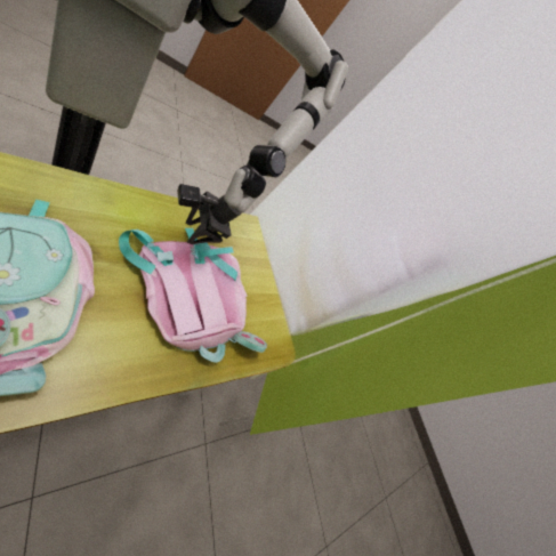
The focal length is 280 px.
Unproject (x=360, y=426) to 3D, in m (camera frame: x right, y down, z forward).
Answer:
(0.574, 1.030, 2.051)

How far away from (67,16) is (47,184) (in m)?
0.350

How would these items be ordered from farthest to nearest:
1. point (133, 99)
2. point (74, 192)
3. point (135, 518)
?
point (135, 518) → point (74, 192) → point (133, 99)

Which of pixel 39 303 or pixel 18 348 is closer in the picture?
pixel 18 348

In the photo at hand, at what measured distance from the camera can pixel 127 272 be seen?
2.308ft

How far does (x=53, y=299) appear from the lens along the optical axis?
0.546 meters

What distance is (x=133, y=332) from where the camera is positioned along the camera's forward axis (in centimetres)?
65.6

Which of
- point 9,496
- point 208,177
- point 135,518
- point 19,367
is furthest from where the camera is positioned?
point 208,177

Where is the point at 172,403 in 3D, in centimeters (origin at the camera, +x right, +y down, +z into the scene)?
(-48.2, 56.5, 134.8)

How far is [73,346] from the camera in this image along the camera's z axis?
577 mm

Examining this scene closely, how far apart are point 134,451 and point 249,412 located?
0.565 m

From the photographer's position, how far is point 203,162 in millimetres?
2203

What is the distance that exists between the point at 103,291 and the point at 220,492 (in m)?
1.142

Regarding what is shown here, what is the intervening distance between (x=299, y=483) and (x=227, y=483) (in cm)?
43.8

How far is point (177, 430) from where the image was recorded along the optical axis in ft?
4.314

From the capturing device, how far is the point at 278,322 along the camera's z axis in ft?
3.119

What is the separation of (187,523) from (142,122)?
2302 millimetres

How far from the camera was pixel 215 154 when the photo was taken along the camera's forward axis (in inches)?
92.16

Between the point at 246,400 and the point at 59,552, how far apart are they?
0.825m

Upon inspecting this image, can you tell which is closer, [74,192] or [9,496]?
[74,192]

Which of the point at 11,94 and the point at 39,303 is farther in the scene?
the point at 11,94

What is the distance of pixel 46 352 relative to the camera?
20.72 inches

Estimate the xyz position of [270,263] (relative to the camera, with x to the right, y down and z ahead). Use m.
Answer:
(-0.032, -0.061, 1.053)
